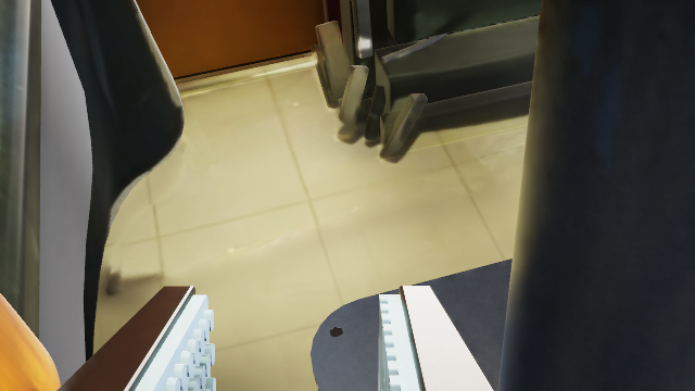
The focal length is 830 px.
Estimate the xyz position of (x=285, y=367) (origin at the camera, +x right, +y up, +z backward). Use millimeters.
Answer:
(-85, -234, -1127)

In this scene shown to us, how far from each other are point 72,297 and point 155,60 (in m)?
0.455

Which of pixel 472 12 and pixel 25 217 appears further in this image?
pixel 472 12

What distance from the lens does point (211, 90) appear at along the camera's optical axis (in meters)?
1.585

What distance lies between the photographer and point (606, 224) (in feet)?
1.340

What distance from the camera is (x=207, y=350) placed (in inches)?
4.68

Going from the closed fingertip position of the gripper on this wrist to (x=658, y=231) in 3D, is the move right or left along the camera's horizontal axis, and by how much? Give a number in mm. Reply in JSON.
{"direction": "right", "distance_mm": 155}

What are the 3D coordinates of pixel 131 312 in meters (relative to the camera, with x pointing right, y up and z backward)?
(-0.315, -0.171, -1.212)

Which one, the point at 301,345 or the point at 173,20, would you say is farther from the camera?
the point at 173,20

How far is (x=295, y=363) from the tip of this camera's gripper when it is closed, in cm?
103.1

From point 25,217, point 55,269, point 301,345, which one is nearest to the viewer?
point 25,217

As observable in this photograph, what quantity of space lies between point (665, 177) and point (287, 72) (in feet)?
4.198

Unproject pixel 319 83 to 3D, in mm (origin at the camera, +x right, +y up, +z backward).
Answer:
(-53, 214, -1580)

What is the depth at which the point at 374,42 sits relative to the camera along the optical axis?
1.450m

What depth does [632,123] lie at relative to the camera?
1.189ft

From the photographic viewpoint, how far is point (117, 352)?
96 millimetres

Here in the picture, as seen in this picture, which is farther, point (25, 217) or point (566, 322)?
point (566, 322)

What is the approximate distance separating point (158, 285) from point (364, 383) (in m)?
0.554

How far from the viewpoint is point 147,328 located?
104 millimetres

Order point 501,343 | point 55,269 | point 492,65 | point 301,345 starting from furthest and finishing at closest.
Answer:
1. point 492,65
2. point 301,345
3. point 501,343
4. point 55,269

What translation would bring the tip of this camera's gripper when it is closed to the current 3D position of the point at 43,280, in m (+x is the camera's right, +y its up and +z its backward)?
(-0.109, -0.007, -0.198)

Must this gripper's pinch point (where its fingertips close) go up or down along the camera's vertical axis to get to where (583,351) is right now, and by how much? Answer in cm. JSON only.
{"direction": "down", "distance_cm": 6.5}

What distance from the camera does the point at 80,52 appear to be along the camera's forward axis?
753 millimetres

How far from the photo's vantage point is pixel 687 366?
18.26 inches

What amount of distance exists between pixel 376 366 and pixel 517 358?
0.263 meters

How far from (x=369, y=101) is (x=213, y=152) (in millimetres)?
302

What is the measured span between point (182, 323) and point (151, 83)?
716 mm
